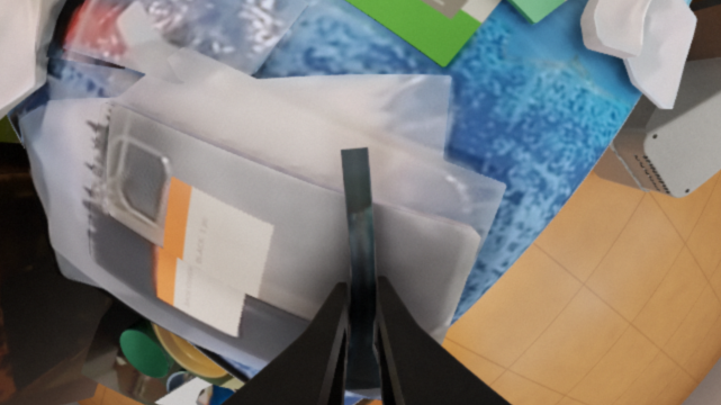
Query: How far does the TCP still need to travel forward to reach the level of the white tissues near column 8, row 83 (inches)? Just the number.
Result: 1.0
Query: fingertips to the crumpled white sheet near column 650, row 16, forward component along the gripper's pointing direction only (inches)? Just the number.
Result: 1.8
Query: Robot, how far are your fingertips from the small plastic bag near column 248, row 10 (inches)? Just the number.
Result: 4.5
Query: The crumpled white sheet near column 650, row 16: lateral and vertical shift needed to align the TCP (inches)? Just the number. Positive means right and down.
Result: (5.3, -4.0)
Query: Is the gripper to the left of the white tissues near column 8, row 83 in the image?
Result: no
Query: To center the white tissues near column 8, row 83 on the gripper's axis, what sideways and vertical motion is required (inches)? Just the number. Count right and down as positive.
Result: (-7.2, -3.3)
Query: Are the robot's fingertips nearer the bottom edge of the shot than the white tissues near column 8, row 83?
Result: yes
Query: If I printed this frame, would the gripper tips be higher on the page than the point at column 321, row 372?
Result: yes
